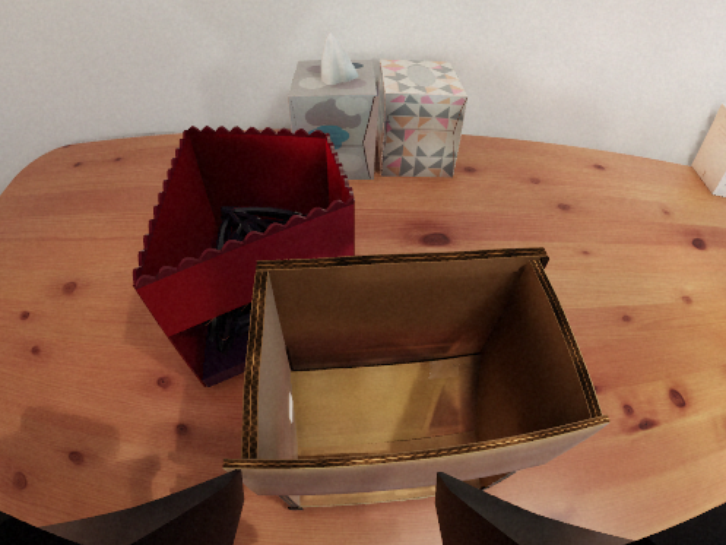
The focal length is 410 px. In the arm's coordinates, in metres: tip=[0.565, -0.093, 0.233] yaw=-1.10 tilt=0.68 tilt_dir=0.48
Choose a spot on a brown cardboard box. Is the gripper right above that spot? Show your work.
Brown cardboard box: pixel (338, 427)
Where the gripper would land: (348, 531)
Error right in the image ≈ -0.008 m
Error up in the image ≈ 0.076 m
Image right, in the arm's axes = (cos(yaw), sin(yaw)) = (cos(-1.10), sin(-1.10)) = (0.454, -0.891)
Image up, in the arm's axes = (-sin(yaw), cos(yaw)) = (0.891, 0.454)
Move = error right * image right + error up * image up = -0.008 * (0.454, -0.891) + 0.076 * (0.891, 0.454) = (0.064, 0.042) m
Goal = tip + move = (0.565, -0.093) + (0.064, 0.042) = (0.629, -0.051) m
Length of the move = sqrt(0.064^2 + 0.042^2) = 0.077 m
Lined up (within 0.02 m)? 0.077 >= 0.02, so no
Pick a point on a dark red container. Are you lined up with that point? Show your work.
Dark red container: pixel (234, 196)
Where the gripper would land: (348, 531)
Error right in the image ≈ -0.116 m
Error up in the image ≈ 0.284 m
Image right, in the arm's axes = (cos(yaw), sin(yaw)) = (cos(-1.10), sin(-1.10)) = (0.454, -0.891)
Image up, in the arm's axes = (-sin(yaw), cos(yaw)) = (0.891, 0.454)
Move = error right * image right + error up * image up = -0.116 * (0.454, -0.891) + 0.284 * (0.891, 0.454) = (0.200, 0.232) m
Goal = tip + move = (0.565, -0.093) + (0.200, 0.232) = (0.765, 0.139) m
Length of the move = sqrt(0.200^2 + 0.232^2) = 0.306 m
Lined up (within 0.02 m)? 0.306 >= 0.02, so no
